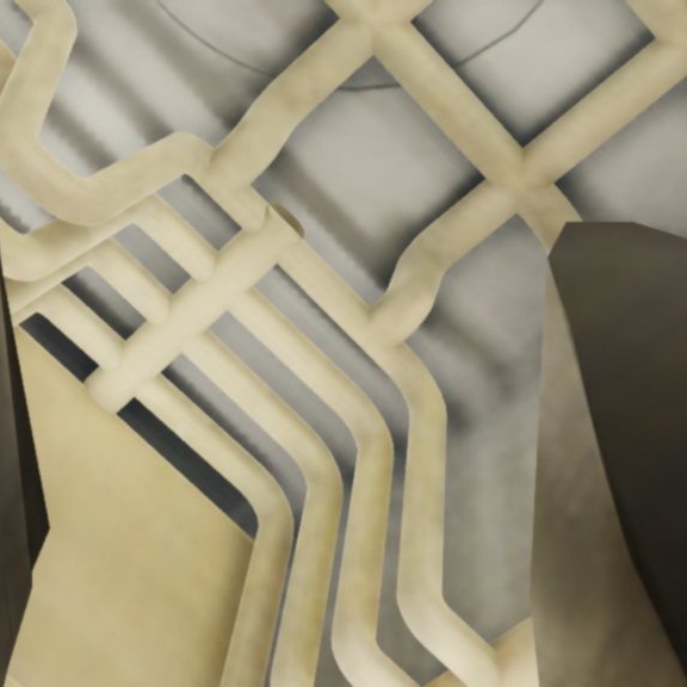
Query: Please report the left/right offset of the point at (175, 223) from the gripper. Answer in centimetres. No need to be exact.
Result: Probably 2 centimetres to the left.
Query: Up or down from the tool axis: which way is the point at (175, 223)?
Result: It's down in the gripper's frame.
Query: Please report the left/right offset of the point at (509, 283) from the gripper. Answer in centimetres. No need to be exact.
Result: Probably 2 centimetres to the right.
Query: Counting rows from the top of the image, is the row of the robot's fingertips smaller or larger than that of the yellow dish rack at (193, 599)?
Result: The row number is smaller for the robot's fingertips.
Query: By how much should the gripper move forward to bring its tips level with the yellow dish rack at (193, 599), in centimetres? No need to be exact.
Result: 5 centimetres.
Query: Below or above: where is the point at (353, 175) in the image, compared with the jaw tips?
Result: The point at (353, 175) appears above the jaw tips in the image.
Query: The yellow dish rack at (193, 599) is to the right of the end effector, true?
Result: no
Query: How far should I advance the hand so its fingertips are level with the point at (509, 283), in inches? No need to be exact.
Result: Close to 3 inches.
